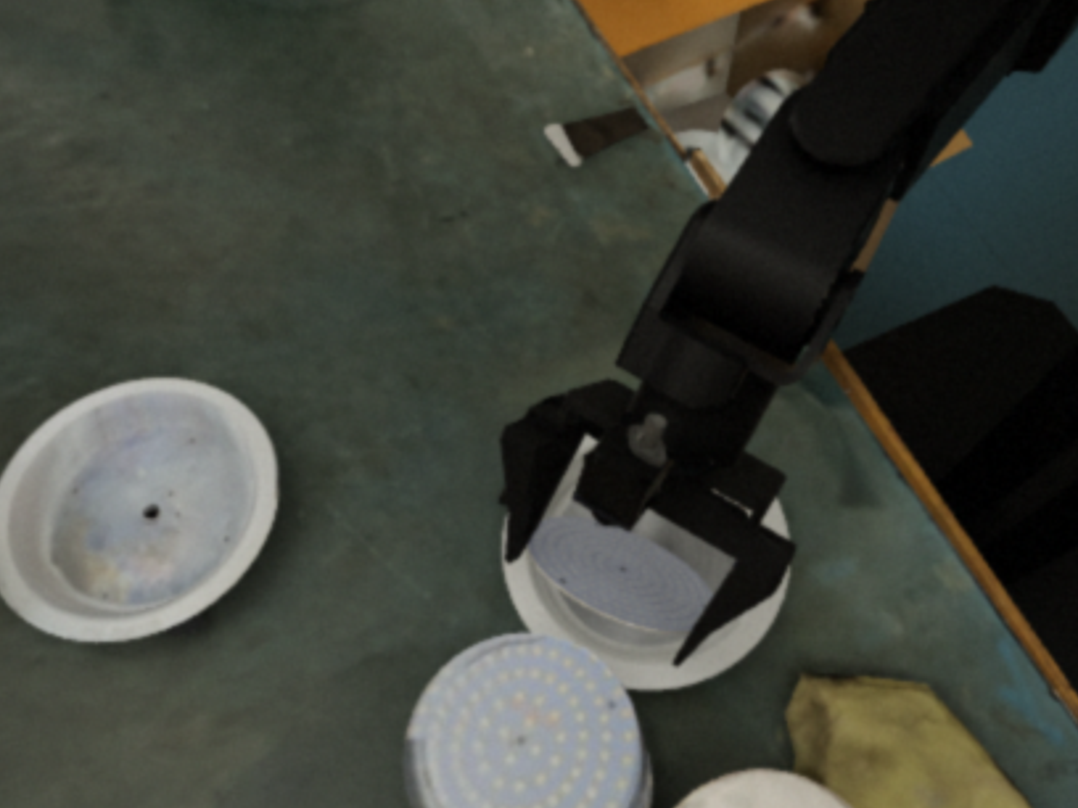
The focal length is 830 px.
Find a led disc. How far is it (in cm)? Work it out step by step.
Position in the image: (513, 719)
Endpoints: (404, 757), (638, 757)
Size in the image = 638 - 404 = 234 px
True size ~ 10.9 cm
Distance = focal length * true size / size in the image = 830 * 10.9 / 234 = 38.7 cm
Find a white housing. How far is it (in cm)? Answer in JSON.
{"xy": [143, 547], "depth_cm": 50.0}
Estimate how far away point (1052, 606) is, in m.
1.013
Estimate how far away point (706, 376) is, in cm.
34.2
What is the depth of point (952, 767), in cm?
45.8
